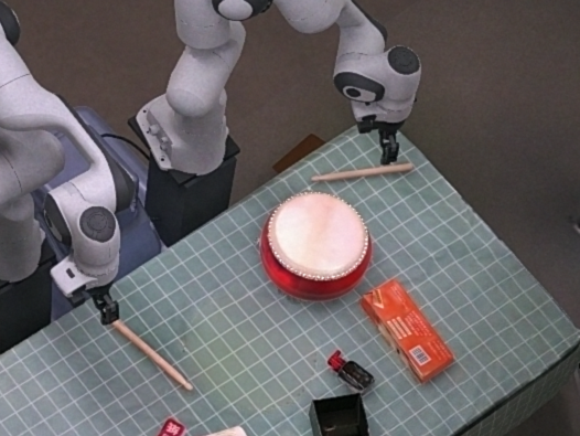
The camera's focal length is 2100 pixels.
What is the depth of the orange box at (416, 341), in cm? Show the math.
Actual span: about 23.1 cm
Edge pixels: (376, 288), (438, 371)
Span in pixels = sqrt((438 - 376)^2 + (371 - 288)^2) = 104 px
Depth = focal length * actual span / span in pixels = 2100 * 23.1 / 104 = 466.4 cm
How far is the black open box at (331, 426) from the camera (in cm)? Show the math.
Actual span: about 11.8 cm
Edge pixels: (312, 430), (367, 421)
Span in pixels = sqrt((367 - 312)^2 + (430 - 421)^2) = 56 px
Depth = focal length * actual span / span in pixels = 2100 * 11.8 / 56 = 442.5 cm
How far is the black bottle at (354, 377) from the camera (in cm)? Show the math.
Actual span: about 7.7 cm
Edge pixels: (341, 367), (370, 389)
Span in pixels = sqrt((370 - 341)^2 + (389 - 367)^2) = 36 px
Depth = focal length * actual span / span in pixels = 2100 * 7.7 / 36 = 449.2 cm
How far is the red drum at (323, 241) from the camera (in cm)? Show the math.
Actual span: about 24.0 cm
Edge pixels: (265, 271), (364, 222)
Span in pixels = sqrt((364 - 265)^2 + (271 - 222)^2) = 110 px
Depth = focal length * actual span / span in pixels = 2100 * 24.0 / 110 = 458.2 cm
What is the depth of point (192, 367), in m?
4.509
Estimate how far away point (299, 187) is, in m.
4.737
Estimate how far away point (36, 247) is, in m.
4.549
